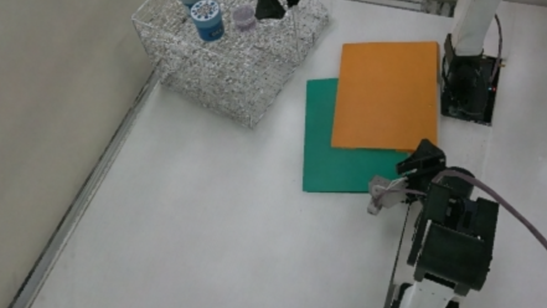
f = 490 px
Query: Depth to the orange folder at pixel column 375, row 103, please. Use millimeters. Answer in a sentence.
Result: The distance from the camera to the orange folder at pixel column 375, row 103 is 1187 millimetres.
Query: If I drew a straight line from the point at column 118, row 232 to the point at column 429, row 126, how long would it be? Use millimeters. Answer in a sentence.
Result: The direct distance between the point at column 118, row 232 and the point at column 429, row 126 works out to 749 millimetres.
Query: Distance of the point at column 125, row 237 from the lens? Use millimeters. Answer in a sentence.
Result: The point at column 125, row 237 is at a depth of 1129 millimetres.
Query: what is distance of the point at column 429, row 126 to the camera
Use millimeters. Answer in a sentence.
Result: The camera sees the point at column 429, row 126 at a depth of 1128 millimetres.
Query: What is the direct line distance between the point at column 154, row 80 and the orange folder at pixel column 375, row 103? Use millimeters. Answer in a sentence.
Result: The distance separating the point at column 154, row 80 and the orange folder at pixel column 375, row 103 is roughly 604 millimetres.
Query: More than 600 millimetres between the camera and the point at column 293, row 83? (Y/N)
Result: Y.
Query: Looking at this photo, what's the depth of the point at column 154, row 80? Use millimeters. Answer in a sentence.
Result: The range from the camera to the point at column 154, row 80 is 1354 millimetres.
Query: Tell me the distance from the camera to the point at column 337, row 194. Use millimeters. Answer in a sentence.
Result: In this image, the depth of the point at column 337, row 194 is roughly 1115 millimetres.
